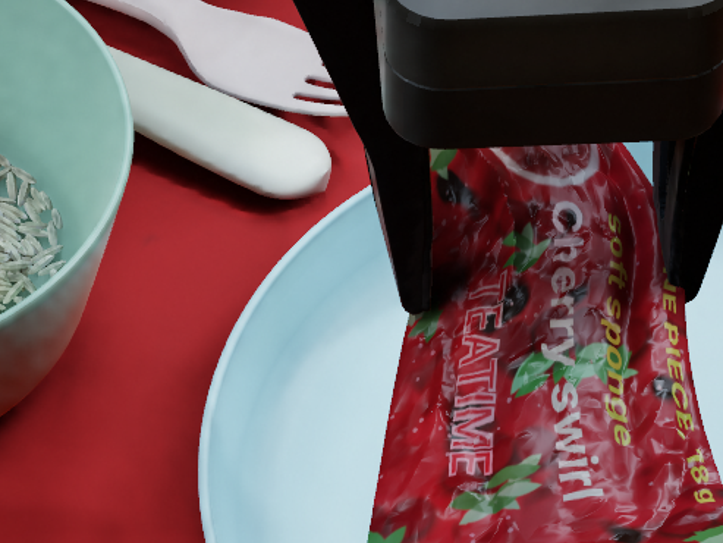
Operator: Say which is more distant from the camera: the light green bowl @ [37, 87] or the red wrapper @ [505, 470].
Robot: The light green bowl is deeper.
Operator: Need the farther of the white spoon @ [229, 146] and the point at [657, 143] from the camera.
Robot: The white spoon @ [229, 146] is more distant.
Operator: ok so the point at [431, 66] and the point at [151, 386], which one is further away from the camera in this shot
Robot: The point at [151, 386] lies farther out.
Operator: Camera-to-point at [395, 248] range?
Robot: It's roughly 41.9 centimetres from the lens.
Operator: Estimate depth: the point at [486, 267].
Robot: About 43.2 centimetres.
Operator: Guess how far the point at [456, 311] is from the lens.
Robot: That's 42.8 centimetres.
